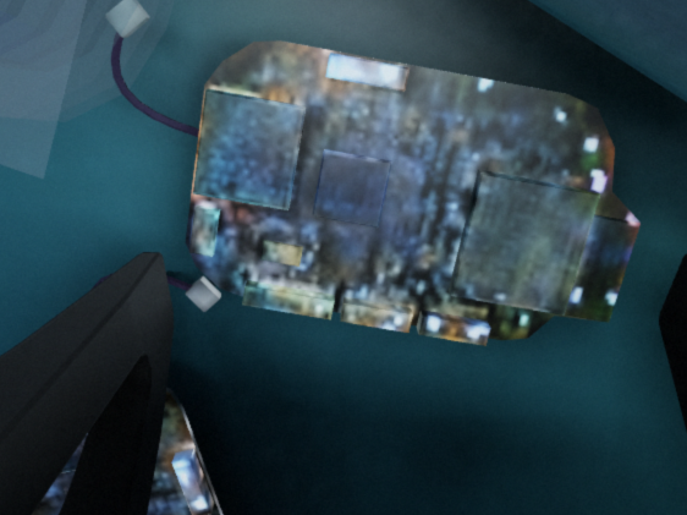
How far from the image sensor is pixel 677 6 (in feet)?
0.224

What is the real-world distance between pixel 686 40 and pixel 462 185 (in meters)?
0.034

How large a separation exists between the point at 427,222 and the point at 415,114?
1.6 cm

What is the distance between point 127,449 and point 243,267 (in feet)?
0.102

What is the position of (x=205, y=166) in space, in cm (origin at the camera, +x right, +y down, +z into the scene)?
(-2.0, -1.3, 9.8)

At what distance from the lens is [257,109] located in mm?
96

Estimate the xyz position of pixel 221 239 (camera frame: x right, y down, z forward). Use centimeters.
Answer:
(-1.8, -0.3, 10.3)

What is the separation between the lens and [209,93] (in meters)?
0.095

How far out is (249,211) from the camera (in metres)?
0.102

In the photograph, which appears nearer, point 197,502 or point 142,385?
point 142,385

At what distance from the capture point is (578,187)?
0.102 m

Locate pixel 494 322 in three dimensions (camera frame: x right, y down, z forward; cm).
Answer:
(2.3, 1.0, 10.8)

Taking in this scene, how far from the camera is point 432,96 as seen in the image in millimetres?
97

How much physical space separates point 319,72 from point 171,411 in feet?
0.192

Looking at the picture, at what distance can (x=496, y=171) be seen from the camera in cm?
10.1

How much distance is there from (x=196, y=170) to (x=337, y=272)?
0.085 feet

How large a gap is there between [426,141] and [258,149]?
2.4 cm

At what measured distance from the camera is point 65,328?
7.2 cm

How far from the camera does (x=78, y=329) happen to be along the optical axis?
0.237 feet
